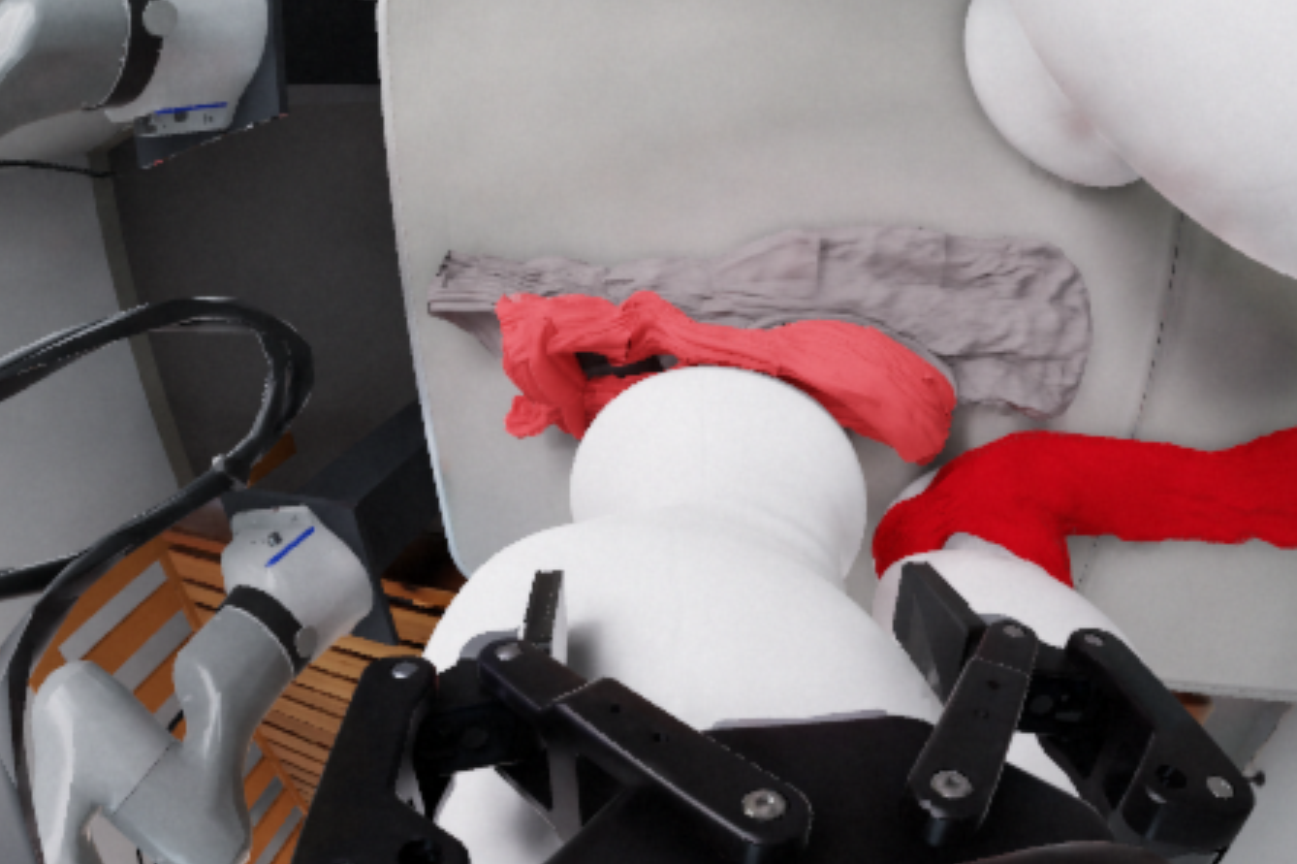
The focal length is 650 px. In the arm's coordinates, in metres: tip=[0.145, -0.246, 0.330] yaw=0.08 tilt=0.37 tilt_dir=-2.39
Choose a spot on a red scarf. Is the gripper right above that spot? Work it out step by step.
Red scarf: pixel (1001, 493)
Where the gripper would land: (785, 334)
Error right in the image ~ 0.162 m
Error up in the image ~ -0.089 m
Image right, in the arm's axes = (cos(yaw), sin(yaw)) = (cos(0.08), sin(0.08)) = (0.997, 0.080)
Image up, in the arm's axes = (-sin(yaw), cos(yaw)) = (-0.080, 0.997)
Move = error right * image right + error up * image up = 0.162 * (0.997, 0.080) + (-0.089) * (-0.080, 0.997) = (0.169, -0.076) m
New position = tip + move = (0.145, -0.246) + (0.169, -0.076) = (0.314, -0.322) m
Length of the move = sqrt(0.169**2 + (-0.076)**2) = 0.185 m
Lined up (within 0.02 m)? 0.185 >= 0.02, so no
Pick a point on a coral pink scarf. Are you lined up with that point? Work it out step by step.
Coral pink scarf: pixel (859, 382)
Where the gripper would land: (785, 334)
Error right in the image ~ 0.045 m
Error up in the image ~ -0.013 m
Image right, in the arm's axes = (cos(yaw), sin(yaw)) = (cos(0.08), sin(0.08)) = (0.997, 0.080)
Image up, in the arm's axes = (-sin(yaw), cos(yaw)) = (-0.080, 0.997)
Move = error right * image right + error up * image up = 0.045 * (0.997, 0.080) + (-0.013) * (-0.080, 0.997) = (0.046, -0.009) m
New position = tip + move = (0.145, -0.246) + (0.046, -0.009) = (0.191, -0.255) m
Length of the move = sqrt(0.046**2 + (-0.009)**2) = 0.047 m
Lined up (within 0.02 m)? 0.047 >= 0.02, so no
